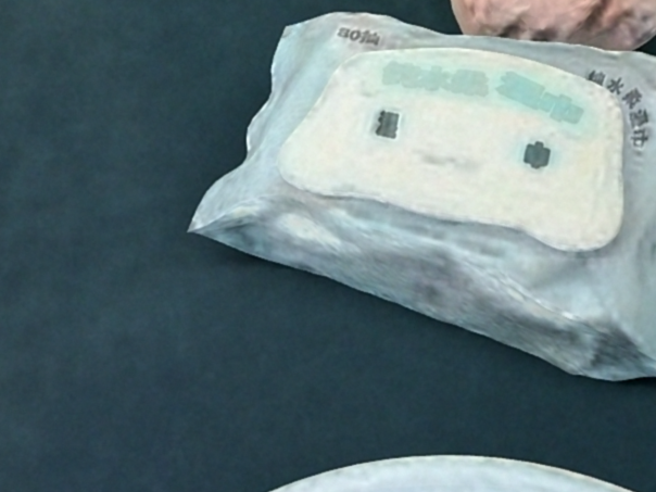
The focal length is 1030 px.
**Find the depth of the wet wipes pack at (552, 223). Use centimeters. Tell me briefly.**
Somewhere near 34.2 cm.

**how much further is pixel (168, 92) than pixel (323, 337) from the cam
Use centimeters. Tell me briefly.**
Around 6.8 cm deeper.

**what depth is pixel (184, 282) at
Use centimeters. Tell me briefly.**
Somewhere near 42.6 cm.

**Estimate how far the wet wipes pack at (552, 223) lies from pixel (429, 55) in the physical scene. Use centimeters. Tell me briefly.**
About 8.3 cm, straight-line.

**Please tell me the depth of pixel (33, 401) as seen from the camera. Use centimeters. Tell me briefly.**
Close to 41.9 cm.

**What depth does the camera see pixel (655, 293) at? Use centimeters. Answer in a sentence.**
Pixel (655, 293) sits about 34.3 cm away.

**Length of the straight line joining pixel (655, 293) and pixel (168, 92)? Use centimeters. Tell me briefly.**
~23.8 cm

